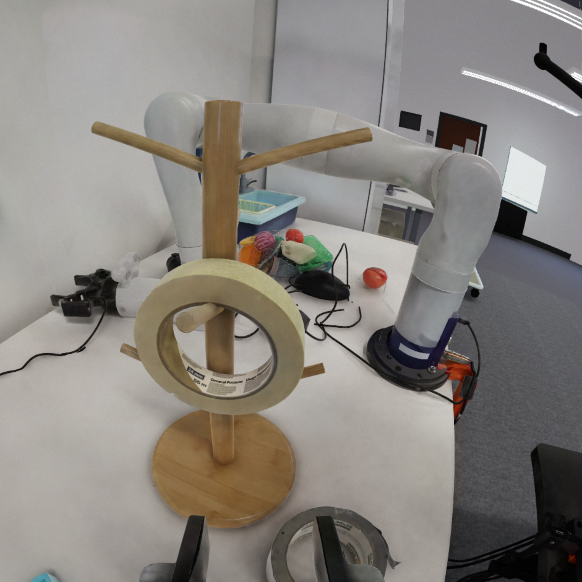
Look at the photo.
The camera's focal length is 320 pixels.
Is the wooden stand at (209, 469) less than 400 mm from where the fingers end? Yep.
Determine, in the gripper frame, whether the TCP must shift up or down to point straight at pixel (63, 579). Down.
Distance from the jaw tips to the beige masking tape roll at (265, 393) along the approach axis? Approx. 110 mm.
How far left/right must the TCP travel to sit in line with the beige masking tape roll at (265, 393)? 1 mm to the right.
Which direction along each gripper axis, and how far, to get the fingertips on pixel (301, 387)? 54 mm to the right, 58 mm down, 340 mm forward.
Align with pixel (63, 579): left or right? Left.
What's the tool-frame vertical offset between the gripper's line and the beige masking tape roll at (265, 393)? 21 mm up.
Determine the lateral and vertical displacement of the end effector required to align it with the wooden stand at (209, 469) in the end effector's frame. 59 mm to the left, 103 mm down.
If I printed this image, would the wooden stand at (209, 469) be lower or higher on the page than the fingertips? Higher.
